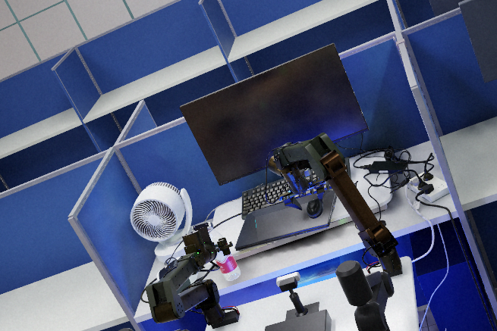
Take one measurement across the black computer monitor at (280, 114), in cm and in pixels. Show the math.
True span ~ 60.9 cm
Endpoints: (200, 147), (351, 86)
Apparent span = sqrt((351 - 200)**2 + (147 - 86)**2) = 163 px
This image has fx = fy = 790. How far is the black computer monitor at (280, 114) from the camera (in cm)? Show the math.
Distance = focal length * true span / apparent span = 790 * 60.9 / 163 = 295.2 cm
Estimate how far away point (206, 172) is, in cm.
323.0
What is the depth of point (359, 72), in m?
2.96
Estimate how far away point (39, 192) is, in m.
3.36
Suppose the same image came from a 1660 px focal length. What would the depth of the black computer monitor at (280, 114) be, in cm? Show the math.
Distance = focal length * true span / apparent span = 1660 * 60.9 / 163 = 620.2 cm
